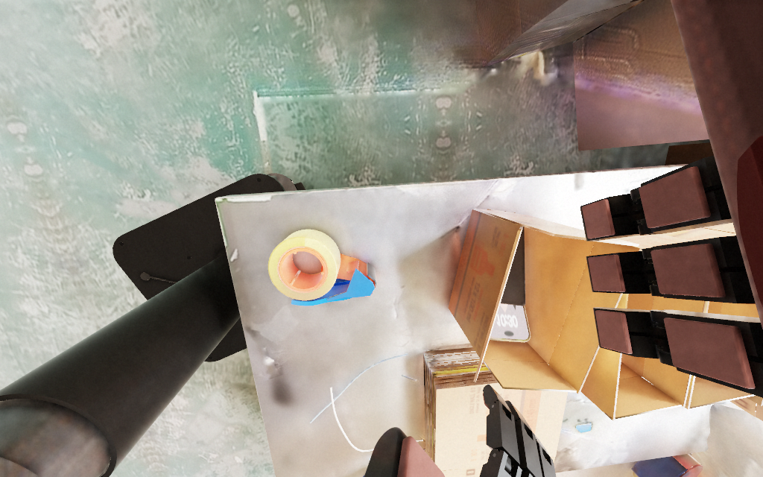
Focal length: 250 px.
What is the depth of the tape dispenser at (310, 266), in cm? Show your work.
Actual span ≈ 15.4 cm
Opposite edges: (269, 273), (358, 259)
Span in pixels = sqrt((358 - 269)^2 + (273 - 259)^2) = 90 px
Distance from the camera = focal length * actual span / span in pixels = 250 * 15.4 / 90 = 42.8 cm
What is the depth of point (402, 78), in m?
1.083
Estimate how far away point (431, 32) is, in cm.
104.8
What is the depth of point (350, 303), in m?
0.498
